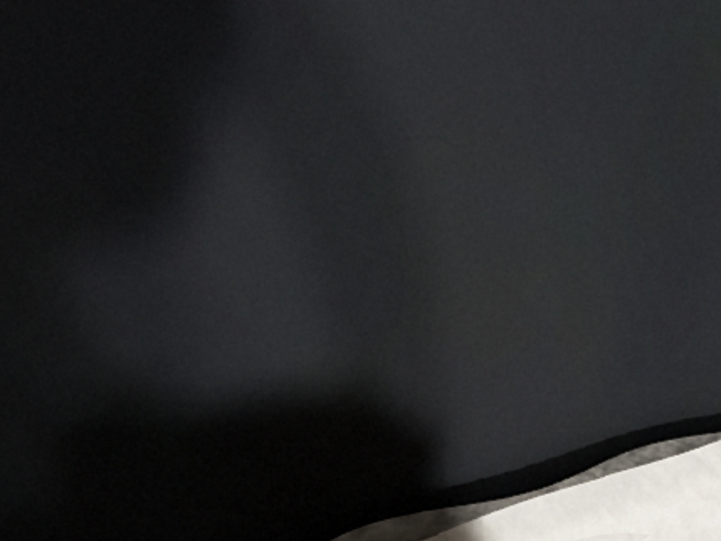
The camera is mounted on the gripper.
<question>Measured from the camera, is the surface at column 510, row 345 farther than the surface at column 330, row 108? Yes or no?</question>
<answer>Yes</answer>
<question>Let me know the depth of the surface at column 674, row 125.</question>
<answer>127mm from the camera.</answer>
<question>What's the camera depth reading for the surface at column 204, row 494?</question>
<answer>That's 118mm.</answer>
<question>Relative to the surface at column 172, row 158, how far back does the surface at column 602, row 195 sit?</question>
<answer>Something like 24mm.</answer>
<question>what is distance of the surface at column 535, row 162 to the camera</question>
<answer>It's roughly 120mm from the lens.</answer>
